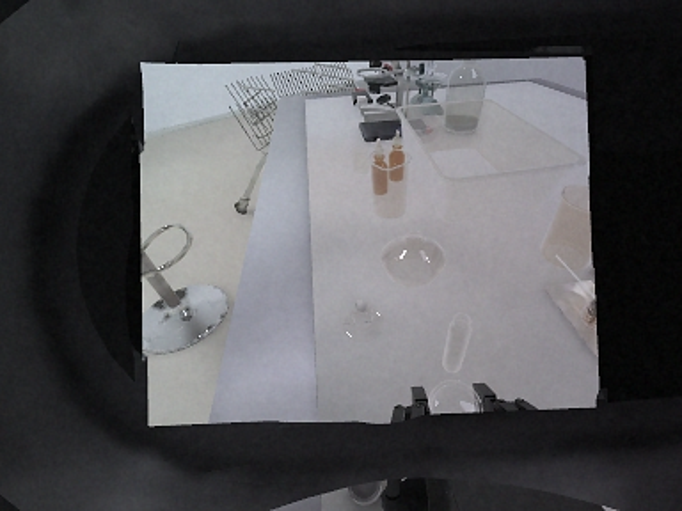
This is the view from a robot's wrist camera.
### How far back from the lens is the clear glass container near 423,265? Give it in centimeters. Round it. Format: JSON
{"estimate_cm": 35}

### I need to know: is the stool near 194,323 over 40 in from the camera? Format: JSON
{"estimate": true}

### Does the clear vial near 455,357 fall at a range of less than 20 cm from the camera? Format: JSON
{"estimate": false}

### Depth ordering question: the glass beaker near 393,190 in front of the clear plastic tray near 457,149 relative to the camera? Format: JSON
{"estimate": true}

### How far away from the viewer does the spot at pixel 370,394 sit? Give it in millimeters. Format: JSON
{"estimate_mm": 286}

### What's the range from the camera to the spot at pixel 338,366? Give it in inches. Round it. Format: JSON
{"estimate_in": 12}

